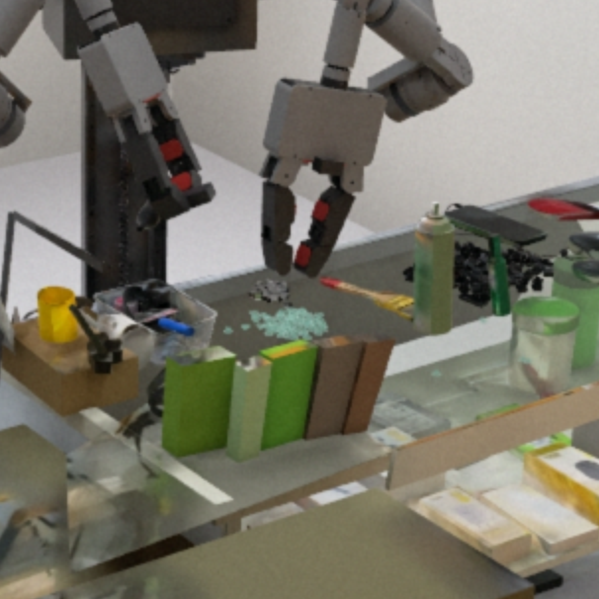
[request] What is the distance between the camera and the narrow box at (248, 400)?
A) 1.8 m B) 6.0 m C) 3.3 m D) 11.1 m
[reply] C) 3.3 m
[request] Does the green aerosol can at (439, 293) sit beyond the 5.2 m mark from the camera?
A) Yes B) No
[reply] B) No
[request] What distance is there between the green box at (295, 406) and the narrow box at (248, 400)?
A) 0.2 m B) 0.3 m C) 0.1 m
[reply] C) 0.1 m
[request] Now find how far the spot at pixel (125, 461) is from the green aerosol can at (439, 293).
A) 0.2 m B) 0.3 m C) 0.6 m D) 1.2 m
[reply] C) 0.6 m
[request] Depth reading at the spot at pixel (337, 364)?
A) 3.4 m B) 5.0 m
[reply] A) 3.4 m
